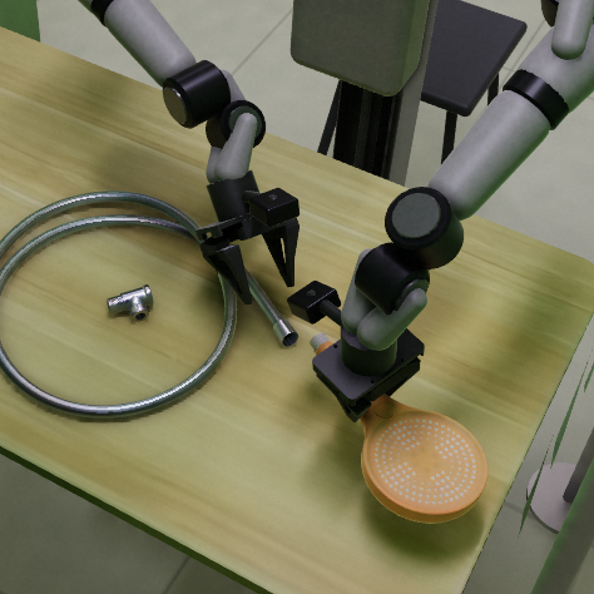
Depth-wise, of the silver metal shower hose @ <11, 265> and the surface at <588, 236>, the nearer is the silver metal shower hose @ <11, 265>.
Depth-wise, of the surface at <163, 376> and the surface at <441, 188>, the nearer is the surface at <441, 188>.
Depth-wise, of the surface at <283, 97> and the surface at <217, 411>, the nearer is the surface at <217, 411>.
